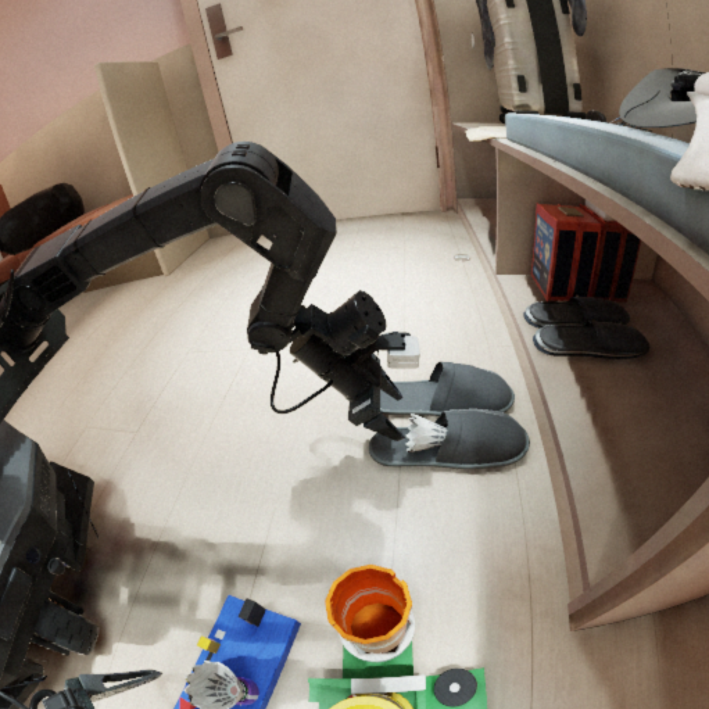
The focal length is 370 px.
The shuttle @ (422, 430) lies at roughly 0.561 m from the camera.
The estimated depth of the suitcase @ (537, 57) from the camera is 0.772 m.
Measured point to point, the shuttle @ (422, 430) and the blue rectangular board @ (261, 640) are 0.387 m apart.
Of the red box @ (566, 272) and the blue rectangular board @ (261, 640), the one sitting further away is the red box.
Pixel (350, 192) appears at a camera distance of 1.595 m.
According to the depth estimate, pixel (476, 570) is 0.428 m from the camera.
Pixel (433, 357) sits 0.801 m from the camera.
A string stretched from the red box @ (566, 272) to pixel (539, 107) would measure 0.619 m.
